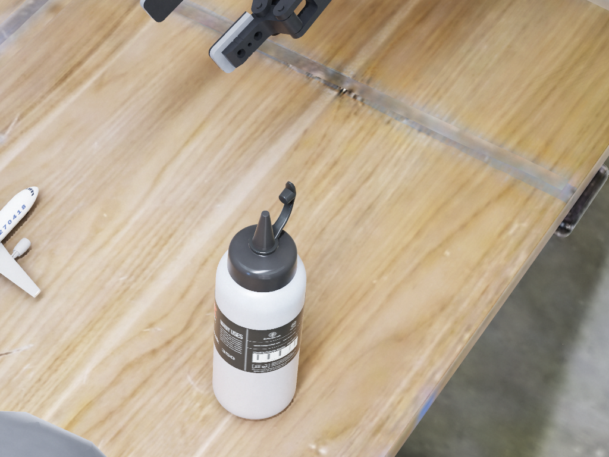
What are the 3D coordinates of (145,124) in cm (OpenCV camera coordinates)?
(-13.1, -8.6, 140.7)

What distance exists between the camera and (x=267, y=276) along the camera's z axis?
111.1cm

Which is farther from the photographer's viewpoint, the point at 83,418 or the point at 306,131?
the point at 306,131

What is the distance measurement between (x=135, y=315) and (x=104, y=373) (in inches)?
2.24

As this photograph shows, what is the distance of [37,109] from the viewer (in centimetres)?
141.1

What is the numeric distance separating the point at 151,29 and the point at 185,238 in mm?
233

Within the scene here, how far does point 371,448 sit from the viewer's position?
1.223 m

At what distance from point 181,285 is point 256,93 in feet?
0.692

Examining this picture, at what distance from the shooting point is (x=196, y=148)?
54.87 inches

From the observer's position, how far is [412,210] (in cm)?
136.6

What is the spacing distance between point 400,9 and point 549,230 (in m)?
0.266

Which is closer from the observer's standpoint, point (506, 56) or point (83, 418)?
point (83, 418)

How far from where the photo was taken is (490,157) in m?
1.407

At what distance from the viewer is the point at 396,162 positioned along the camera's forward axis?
139.7 cm

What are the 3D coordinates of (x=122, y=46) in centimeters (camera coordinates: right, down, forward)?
(-15.5, -15.5, 146.2)

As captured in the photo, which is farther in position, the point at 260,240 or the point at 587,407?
the point at 587,407

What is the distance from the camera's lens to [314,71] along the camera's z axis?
1.457m

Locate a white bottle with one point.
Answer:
[268, 338]

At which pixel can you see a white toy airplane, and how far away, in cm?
[19,206], 131.5 cm
